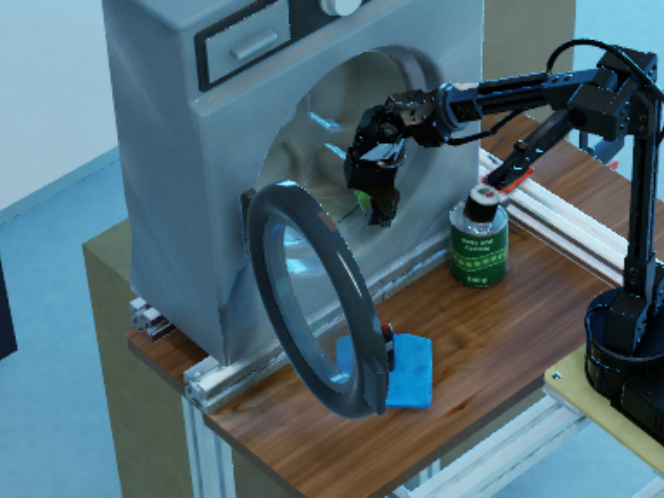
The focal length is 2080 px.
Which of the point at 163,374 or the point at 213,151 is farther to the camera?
the point at 163,374

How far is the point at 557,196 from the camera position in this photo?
2466 millimetres

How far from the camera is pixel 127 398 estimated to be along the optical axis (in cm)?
279.2

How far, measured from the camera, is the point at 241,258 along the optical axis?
7.013 feet

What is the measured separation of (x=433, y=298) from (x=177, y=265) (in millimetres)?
321

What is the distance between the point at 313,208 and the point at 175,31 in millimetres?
209

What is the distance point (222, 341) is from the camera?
2193 millimetres

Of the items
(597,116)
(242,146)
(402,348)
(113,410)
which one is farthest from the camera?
(113,410)

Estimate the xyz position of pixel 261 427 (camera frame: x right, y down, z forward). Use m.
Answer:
(-0.074, 0.190, 2.208)

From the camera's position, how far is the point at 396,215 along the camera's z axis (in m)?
2.299

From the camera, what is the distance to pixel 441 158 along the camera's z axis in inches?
90.29

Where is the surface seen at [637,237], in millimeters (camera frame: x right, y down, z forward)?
(300, -11, 2043)

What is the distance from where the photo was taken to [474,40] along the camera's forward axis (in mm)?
2225

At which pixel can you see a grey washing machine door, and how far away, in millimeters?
(280, 222), 2014 millimeters

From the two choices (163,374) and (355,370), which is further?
(163,374)

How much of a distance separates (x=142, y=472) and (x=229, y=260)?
0.827m

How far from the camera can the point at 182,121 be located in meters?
2.019

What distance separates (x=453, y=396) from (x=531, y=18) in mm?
610

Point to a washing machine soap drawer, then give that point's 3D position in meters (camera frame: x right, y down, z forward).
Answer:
[222, 56], at (-0.105, -0.184, 1.979)
